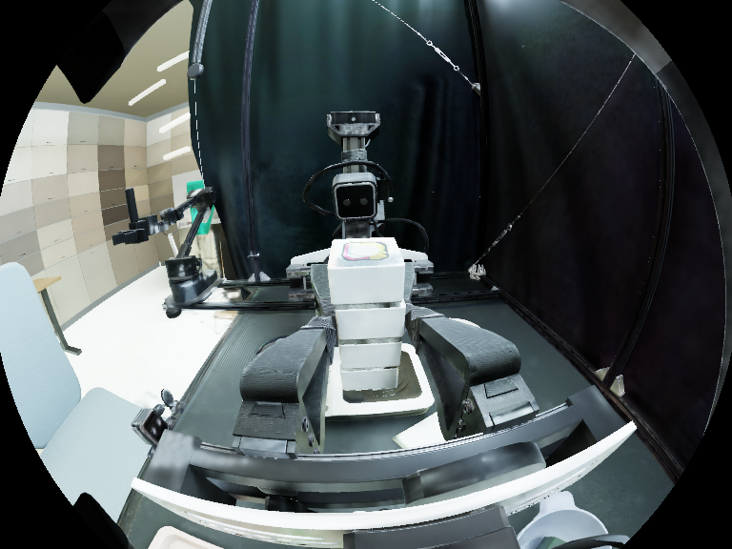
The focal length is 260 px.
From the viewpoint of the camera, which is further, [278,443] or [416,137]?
[416,137]

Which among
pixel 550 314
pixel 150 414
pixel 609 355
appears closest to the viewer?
pixel 150 414

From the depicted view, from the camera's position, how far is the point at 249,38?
0.509 metres

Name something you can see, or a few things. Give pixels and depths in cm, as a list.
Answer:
- white box [383,379]: 16.0 cm

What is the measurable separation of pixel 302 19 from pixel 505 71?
2.114 ft

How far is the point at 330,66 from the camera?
0.596 m

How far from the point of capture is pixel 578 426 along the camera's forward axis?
0.052m

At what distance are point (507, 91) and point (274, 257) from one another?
87.7cm

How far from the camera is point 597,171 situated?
1.029ft

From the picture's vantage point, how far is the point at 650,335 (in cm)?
21.6

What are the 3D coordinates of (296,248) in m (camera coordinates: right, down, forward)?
(-0.217, -0.082, 0.788)

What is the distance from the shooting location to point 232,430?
11.47 inches

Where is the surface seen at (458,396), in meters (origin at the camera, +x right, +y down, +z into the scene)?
(0.041, 0.054, 0.100)

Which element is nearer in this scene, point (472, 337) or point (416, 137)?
point (472, 337)

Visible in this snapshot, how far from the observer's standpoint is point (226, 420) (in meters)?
0.306

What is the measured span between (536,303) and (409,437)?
0.468m

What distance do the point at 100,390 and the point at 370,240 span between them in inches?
37.92

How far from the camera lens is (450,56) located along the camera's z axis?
58.5cm
